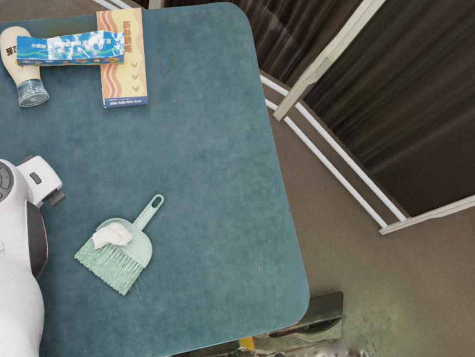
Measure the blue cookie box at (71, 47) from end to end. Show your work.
Actual size: about 20.5 cm
Edges: (16, 49), (125, 47)
Size in the image = sqrt((125 - 16)^2 + (49 - 47)^2) = 109 px
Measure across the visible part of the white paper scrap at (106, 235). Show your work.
Actual size: about 7.0 cm
Edges: (92, 237), (129, 232)
Size in the image = sqrt((129 - 92)^2 + (237 - 232)^2) = 37 px
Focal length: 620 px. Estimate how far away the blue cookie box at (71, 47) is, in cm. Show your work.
Distance = focal length * actual size / size in the image = 620 * 20.5 / 109 = 116.6 cm
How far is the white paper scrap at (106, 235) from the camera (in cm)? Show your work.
Distance = focal length * actual size / size in the image = 620 * 7.0 / 37 = 117.3 cm
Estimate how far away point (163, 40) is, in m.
1.362
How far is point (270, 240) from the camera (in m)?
1.257
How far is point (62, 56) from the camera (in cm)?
120.6
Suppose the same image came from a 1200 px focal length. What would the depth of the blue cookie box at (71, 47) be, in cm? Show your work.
Distance = focal length * actual size / size in the image = 1200 * 20.5 / 109 = 225.7 cm
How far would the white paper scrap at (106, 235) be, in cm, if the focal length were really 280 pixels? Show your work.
Distance = focal length * actual size / size in the image = 280 * 7.0 / 37 = 53.0 cm
